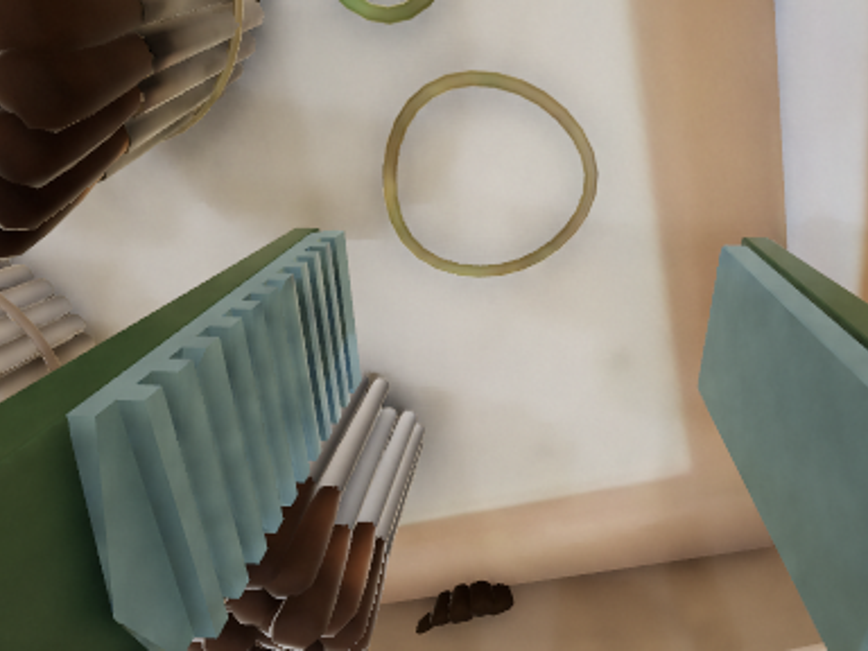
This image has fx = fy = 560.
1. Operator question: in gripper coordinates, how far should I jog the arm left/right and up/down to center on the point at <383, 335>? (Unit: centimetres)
3.4 to the left, 2.5 down
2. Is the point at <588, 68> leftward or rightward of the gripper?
right
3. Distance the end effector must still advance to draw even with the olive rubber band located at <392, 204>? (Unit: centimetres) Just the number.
3.9
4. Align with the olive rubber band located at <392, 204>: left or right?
left
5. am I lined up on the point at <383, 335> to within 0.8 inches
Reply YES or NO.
NO
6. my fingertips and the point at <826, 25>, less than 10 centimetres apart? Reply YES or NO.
YES
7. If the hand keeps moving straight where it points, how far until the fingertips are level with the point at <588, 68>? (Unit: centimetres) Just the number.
4.1
